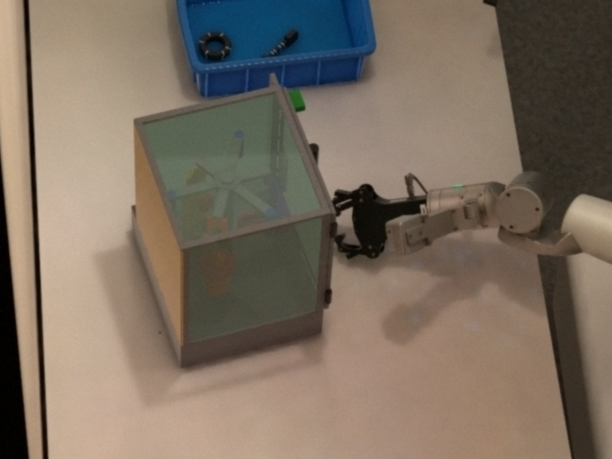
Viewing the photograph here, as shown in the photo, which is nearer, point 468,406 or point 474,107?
point 468,406

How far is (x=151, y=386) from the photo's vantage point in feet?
10.658

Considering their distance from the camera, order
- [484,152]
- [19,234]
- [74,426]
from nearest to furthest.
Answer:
[19,234]
[74,426]
[484,152]

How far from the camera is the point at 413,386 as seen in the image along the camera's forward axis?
326.3 centimetres

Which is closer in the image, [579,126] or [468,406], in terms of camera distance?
[468,406]

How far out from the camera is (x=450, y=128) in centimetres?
348.8

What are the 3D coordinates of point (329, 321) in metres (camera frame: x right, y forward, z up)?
(0.029, 3.312, -0.113)

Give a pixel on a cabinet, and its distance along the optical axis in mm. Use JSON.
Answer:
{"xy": [241, 214], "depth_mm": 3087}

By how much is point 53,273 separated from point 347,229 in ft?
1.220

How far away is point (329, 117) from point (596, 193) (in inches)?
38.21

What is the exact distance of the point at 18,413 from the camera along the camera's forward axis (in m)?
2.467

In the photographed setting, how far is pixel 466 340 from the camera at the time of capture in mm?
3303

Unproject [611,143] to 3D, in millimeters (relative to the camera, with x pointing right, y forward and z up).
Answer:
(499, 4412, 141)

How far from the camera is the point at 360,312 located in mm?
3321

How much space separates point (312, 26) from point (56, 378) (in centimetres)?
63.1

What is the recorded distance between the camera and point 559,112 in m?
4.443

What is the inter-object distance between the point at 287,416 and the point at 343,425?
6.8cm

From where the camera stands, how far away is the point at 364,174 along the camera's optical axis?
11.290 ft

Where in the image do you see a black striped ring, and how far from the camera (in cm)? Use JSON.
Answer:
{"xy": [217, 37], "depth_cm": 354.2}
